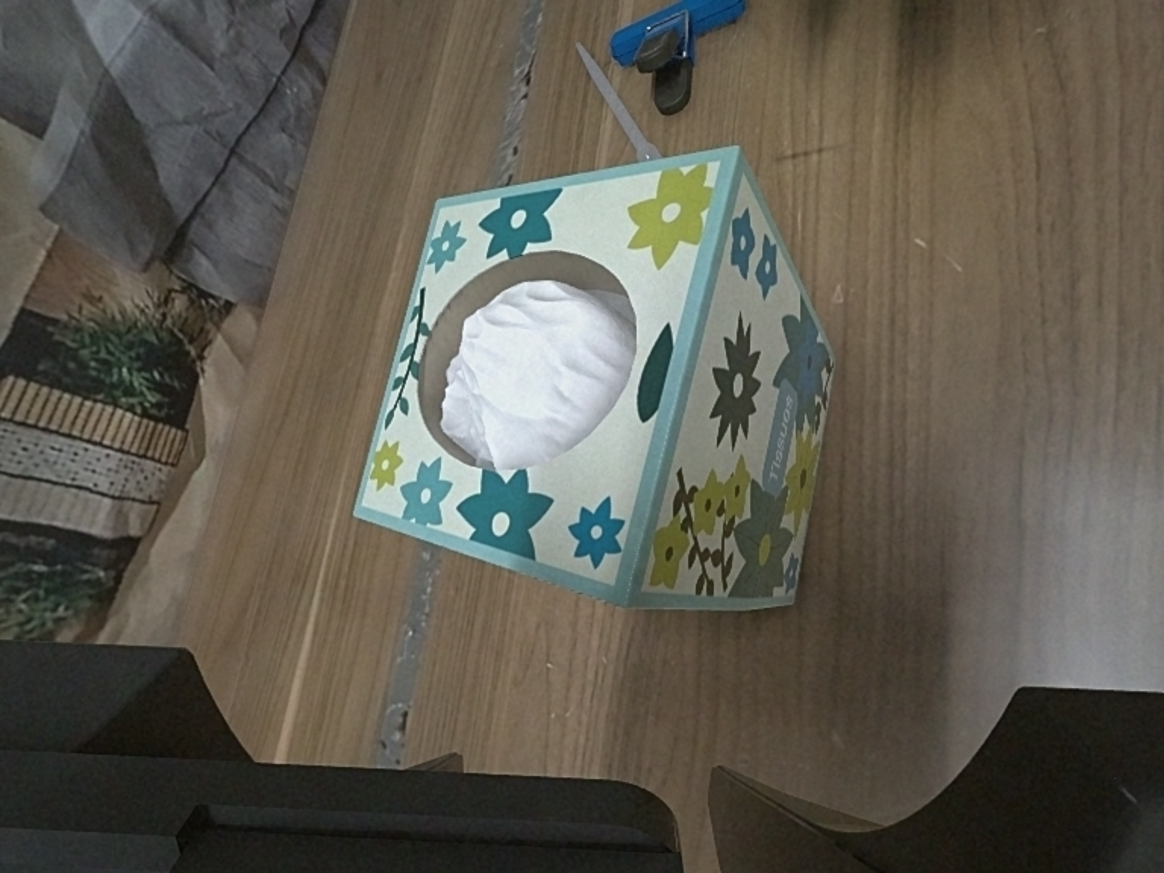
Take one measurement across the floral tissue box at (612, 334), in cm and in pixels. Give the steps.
Physical size: about 11.1 cm
Endpoints: (568, 589), (643, 162)
Apparent size = sqrt((643 - 568)^2 + (589 - 162)^2) = 434 px
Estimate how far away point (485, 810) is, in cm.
3.6
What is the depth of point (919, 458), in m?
0.224
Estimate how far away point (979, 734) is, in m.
0.195
